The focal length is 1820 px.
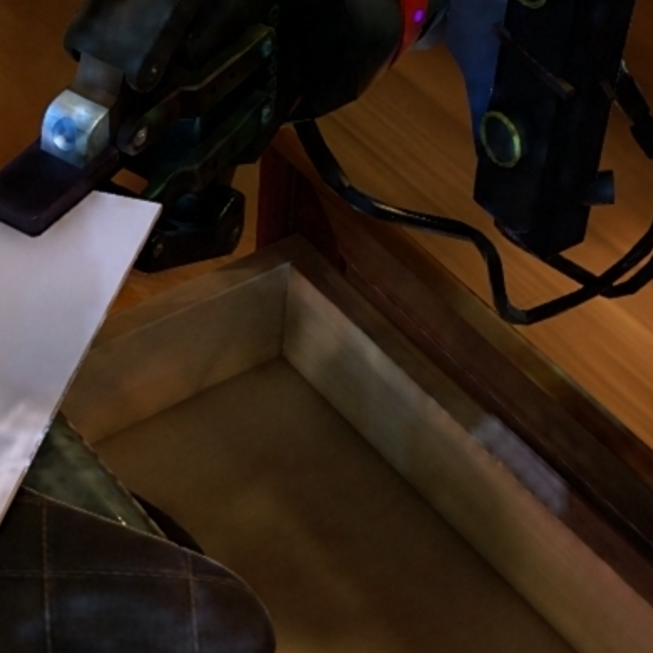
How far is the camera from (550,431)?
880mm

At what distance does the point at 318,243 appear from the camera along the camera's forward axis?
99.2 cm

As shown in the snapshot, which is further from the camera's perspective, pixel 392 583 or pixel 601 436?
pixel 392 583

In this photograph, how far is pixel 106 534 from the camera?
1.533 ft

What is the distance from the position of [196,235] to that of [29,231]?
3.46 inches

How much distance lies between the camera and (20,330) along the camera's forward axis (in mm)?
464

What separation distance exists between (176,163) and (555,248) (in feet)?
0.47

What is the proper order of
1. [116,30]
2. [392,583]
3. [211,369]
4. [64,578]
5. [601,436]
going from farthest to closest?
[211,369]
[392,583]
[601,436]
[116,30]
[64,578]

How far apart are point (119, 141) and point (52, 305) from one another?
6.0cm

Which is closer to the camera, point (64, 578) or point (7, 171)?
point (64, 578)

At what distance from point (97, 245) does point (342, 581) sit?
0.43 m

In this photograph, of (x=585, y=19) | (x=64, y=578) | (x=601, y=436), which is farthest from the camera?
(x=601, y=436)

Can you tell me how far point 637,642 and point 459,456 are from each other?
0.407ft

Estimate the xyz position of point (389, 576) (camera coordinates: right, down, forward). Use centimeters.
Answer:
(3.0, 12.1, 88.7)

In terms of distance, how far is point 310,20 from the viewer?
22.12 inches

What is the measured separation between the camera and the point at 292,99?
58.6 cm

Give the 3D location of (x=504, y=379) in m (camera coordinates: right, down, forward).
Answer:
(0.086, 0.026, 0.894)

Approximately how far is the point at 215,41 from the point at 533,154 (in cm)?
11.9

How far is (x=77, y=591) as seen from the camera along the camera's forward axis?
17.53 inches

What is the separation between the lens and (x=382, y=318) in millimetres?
923

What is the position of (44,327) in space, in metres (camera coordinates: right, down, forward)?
(-0.072, 0.000, 0.465)

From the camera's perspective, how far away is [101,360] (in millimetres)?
902

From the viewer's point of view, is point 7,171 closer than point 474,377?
Yes
